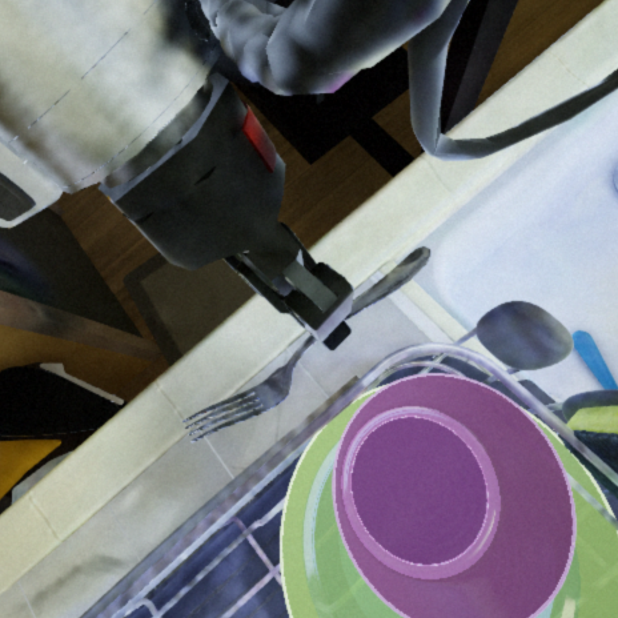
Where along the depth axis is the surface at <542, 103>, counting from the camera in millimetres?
It's roughly 378 millimeters from the lens.
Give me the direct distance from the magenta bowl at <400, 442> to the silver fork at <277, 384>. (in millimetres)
They're about 92 millimeters apart.
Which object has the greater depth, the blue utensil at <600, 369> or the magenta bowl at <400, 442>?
The blue utensil, by depth.
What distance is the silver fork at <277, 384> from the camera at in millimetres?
Looks like 274 millimeters.
